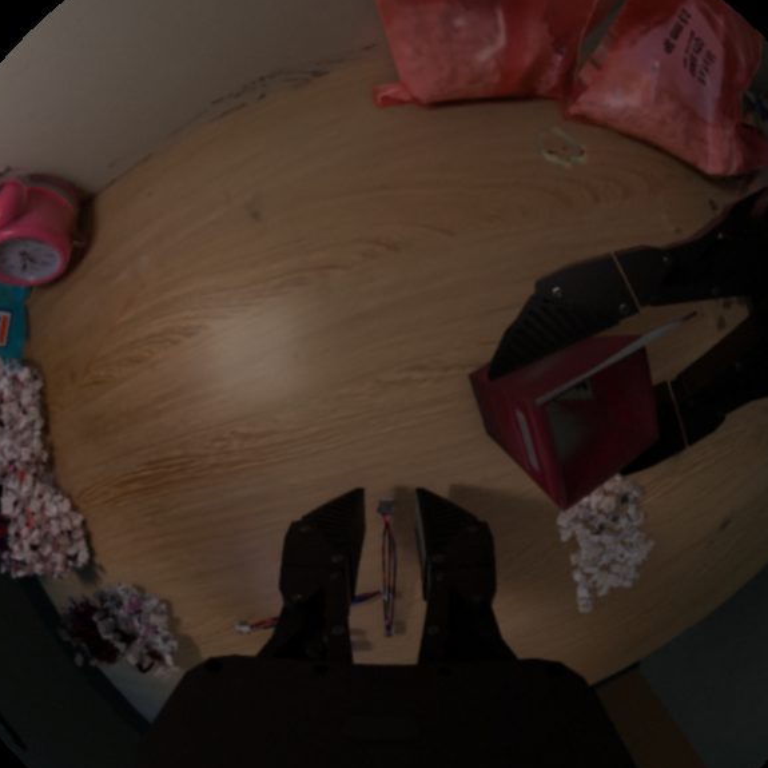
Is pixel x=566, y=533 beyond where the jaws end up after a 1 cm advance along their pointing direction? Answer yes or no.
Yes
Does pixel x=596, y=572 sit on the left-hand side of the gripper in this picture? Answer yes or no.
No
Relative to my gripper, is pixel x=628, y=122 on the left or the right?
right
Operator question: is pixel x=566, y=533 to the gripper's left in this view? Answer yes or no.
No
